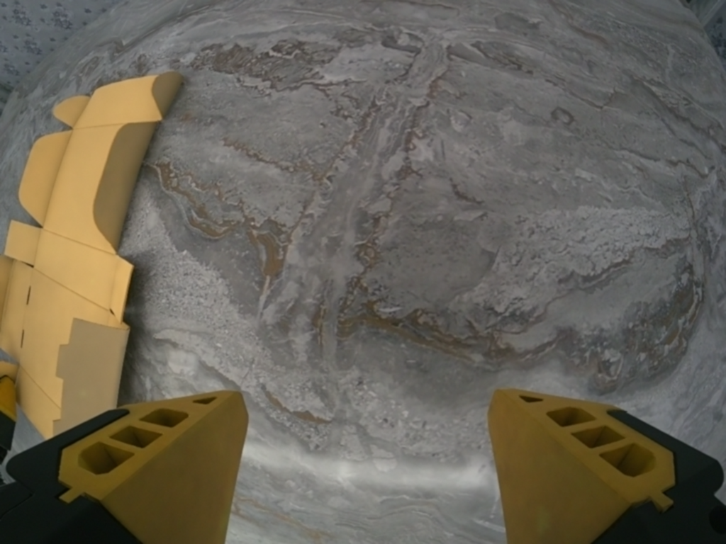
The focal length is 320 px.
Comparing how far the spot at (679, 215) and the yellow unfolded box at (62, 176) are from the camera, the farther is the yellow unfolded box at (62, 176).
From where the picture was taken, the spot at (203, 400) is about 8cm away.
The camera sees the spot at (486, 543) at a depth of 13cm.
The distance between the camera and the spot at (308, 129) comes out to 17cm.
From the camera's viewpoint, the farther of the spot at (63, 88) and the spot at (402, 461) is the spot at (63, 88).
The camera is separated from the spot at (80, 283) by 18cm.
